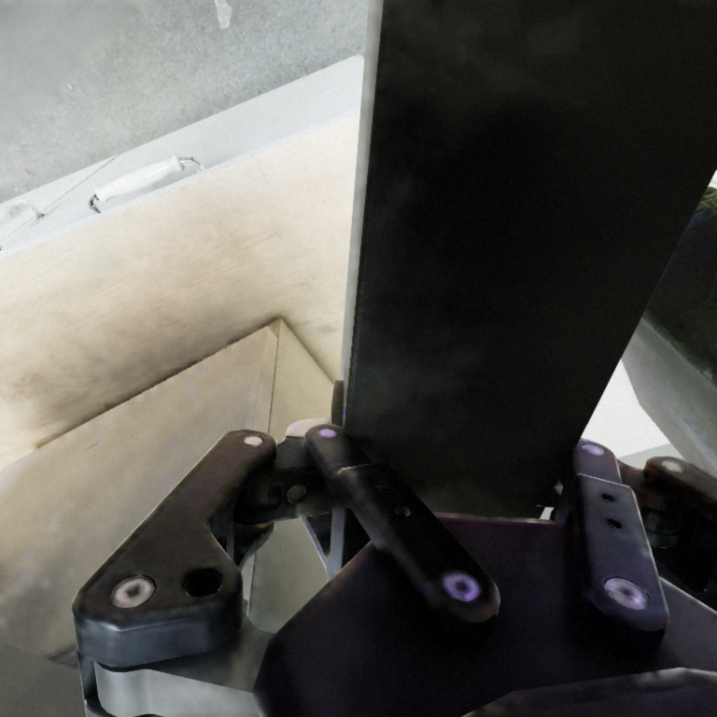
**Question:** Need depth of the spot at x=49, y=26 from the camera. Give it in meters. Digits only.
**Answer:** 1.05

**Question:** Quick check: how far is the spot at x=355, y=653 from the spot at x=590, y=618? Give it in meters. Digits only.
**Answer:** 0.04

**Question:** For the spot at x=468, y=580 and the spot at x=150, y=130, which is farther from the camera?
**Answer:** spot at x=150, y=130

